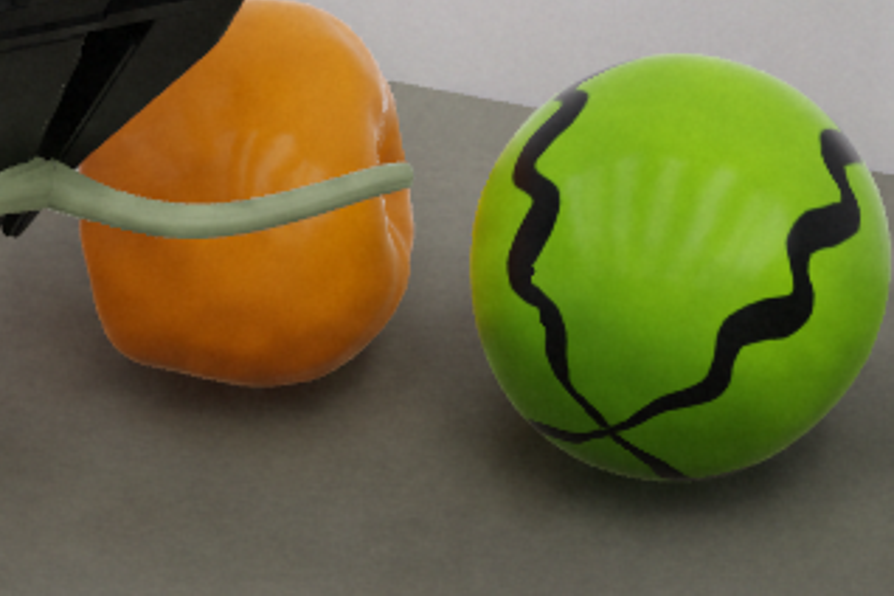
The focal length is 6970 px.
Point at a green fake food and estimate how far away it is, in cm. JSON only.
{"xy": [704, 282], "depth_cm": 135.8}
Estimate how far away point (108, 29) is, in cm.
124.0
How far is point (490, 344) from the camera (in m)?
1.389
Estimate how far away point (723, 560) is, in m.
1.374
